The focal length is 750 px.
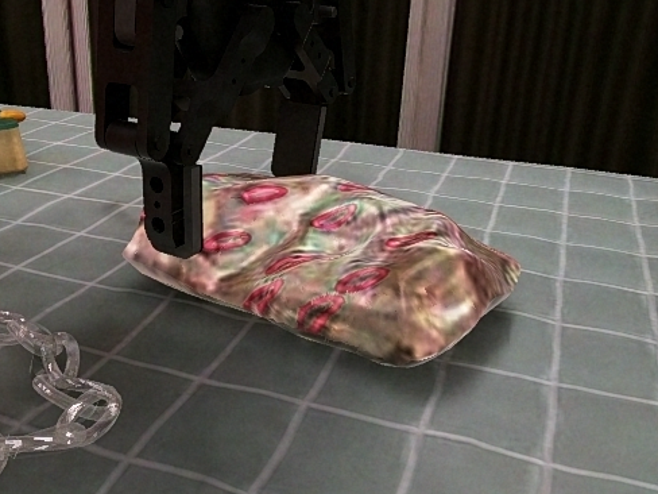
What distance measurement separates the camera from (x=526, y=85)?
2.541 ft

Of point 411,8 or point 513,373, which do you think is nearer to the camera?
point 513,373

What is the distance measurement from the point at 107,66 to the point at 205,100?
3.7 centimetres

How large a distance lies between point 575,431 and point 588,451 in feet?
0.037

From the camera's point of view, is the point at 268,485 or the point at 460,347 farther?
the point at 460,347

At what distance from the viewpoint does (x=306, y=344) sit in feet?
0.951

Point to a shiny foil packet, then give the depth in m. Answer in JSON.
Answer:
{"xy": [378, 309], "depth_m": 0.260}

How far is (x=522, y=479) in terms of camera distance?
22.7 cm

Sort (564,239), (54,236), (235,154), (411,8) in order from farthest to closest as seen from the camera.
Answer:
(411,8) > (235,154) > (564,239) > (54,236)

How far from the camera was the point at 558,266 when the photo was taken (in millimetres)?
380

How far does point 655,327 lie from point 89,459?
0.770 ft

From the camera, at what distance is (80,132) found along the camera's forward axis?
22.32 inches

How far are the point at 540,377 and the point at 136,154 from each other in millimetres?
166

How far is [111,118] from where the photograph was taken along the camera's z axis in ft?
0.853

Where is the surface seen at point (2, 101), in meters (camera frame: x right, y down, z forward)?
(-0.454, -0.201, 1.021)

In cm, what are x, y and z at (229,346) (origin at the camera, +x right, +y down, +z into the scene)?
(-3.8, 3.8, 29.0)

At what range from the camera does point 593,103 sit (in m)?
0.728

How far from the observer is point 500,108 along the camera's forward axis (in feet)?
2.628
